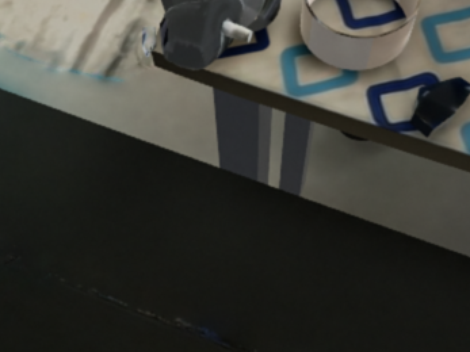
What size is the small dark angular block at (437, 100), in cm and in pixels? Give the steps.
Actual size ≈ 4.5 cm
Edges: (415, 127), (456, 77)
Size in the image = √((456 - 415)² + (127 - 77)²) = 65 px
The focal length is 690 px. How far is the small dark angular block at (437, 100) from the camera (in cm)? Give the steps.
Distance = focal length · actual size / size in the image = 690 · 4.5 / 65 = 47.8 cm
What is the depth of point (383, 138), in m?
0.484
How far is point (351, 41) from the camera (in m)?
0.465
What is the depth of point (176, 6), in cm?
44.0
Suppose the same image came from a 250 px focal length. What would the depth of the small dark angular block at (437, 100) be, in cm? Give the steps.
Distance = focal length · actual size / size in the image = 250 · 4.5 / 65 = 17.3 cm
